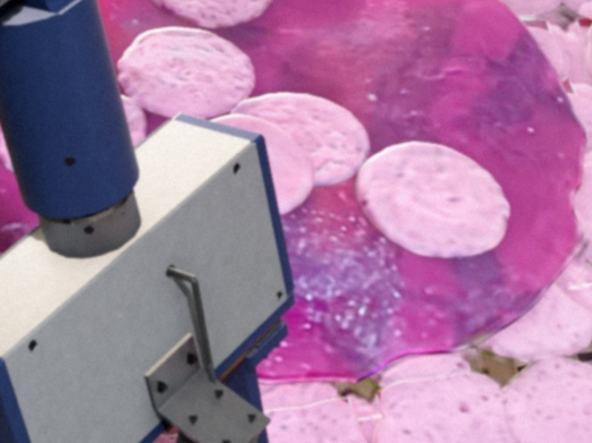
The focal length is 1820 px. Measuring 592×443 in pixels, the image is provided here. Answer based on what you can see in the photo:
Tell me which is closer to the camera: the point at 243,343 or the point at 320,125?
the point at 243,343

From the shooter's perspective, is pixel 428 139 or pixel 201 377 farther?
pixel 428 139

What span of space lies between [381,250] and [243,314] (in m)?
0.252

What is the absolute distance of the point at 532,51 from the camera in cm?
109.2

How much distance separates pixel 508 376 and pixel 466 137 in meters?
0.154

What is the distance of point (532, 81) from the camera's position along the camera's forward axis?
107.4cm

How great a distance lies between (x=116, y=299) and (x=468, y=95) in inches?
17.41

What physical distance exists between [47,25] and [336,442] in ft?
1.187

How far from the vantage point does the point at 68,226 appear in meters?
0.643

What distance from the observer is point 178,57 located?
103.4 cm

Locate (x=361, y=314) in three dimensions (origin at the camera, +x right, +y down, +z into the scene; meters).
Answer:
(0.034, 0.048, 0.937)

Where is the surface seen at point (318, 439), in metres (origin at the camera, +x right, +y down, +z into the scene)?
(0.011, 0.107, 0.895)

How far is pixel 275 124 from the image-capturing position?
1008mm

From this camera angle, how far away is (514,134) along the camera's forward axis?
1.039 metres

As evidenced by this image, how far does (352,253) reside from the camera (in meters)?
0.956

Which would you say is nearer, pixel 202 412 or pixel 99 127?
pixel 99 127

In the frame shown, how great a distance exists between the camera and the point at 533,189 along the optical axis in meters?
1.015

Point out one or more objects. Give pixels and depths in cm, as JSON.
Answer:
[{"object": "pink disc", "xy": [438, 203], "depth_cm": 98.0}]
